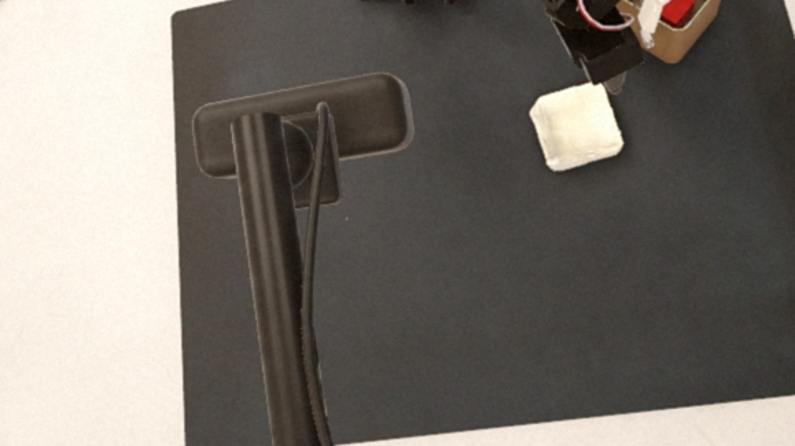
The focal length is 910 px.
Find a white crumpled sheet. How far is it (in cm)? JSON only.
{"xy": [569, 125], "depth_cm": 88.4}
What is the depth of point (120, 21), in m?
1.055
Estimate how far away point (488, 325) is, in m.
0.845
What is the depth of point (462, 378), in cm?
83.6
